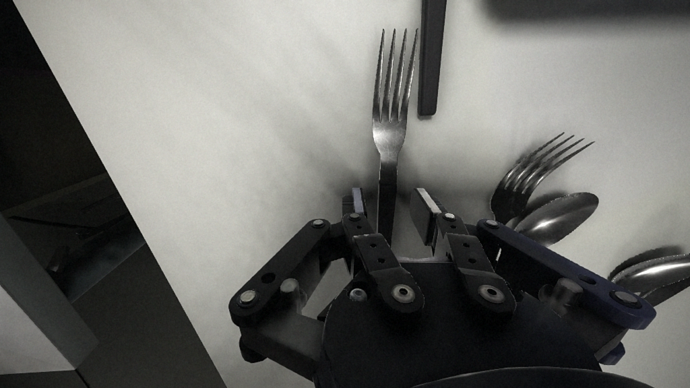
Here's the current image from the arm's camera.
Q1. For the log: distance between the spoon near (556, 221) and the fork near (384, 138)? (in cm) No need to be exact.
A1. About 14 centimetres.

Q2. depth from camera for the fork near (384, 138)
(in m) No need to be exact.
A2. About 0.15 metres.

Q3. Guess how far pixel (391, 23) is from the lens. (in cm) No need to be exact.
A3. About 13 centimetres.

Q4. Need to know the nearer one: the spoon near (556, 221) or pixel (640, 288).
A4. The spoon near (556, 221).

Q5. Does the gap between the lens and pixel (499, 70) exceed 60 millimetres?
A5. Yes.

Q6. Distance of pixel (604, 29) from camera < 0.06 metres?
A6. No.

